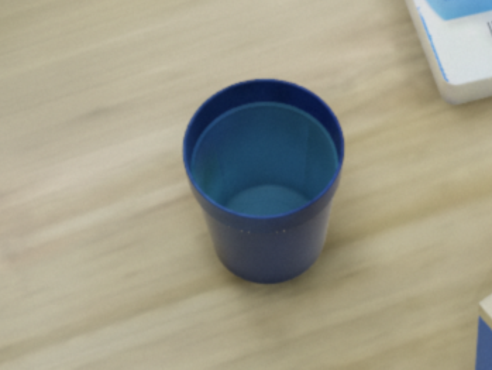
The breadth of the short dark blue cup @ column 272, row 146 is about 0.2 feet.
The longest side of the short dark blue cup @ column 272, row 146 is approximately 0.3 feet.
